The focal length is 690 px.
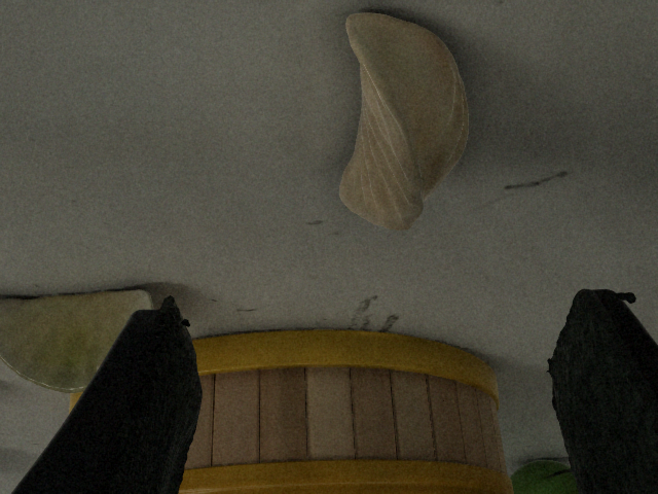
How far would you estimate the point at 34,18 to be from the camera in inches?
5.06

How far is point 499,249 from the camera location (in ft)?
0.735

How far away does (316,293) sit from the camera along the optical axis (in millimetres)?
249

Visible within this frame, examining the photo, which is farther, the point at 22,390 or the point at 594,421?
the point at 22,390

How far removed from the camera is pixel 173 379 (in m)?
0.090

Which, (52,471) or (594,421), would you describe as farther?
(594,421)

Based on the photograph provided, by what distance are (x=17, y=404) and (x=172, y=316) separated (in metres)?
0.311

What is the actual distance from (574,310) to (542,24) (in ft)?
0.213

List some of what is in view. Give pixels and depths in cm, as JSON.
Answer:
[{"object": "off-white dumpling", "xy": [396, 164], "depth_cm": 13.4}]

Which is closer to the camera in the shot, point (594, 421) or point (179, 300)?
point (594, 421)

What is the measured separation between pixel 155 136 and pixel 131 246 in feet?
0.190

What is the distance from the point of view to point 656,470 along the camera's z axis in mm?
79

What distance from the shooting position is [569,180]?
7.42 inches

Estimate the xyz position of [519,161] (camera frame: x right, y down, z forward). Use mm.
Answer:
(49, -22, 179)

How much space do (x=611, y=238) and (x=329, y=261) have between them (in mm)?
90

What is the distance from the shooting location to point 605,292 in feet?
0.317

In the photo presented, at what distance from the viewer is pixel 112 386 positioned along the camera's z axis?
0.082 m

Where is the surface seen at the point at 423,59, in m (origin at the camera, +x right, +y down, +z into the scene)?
(0.018, -0.035, 0.129)
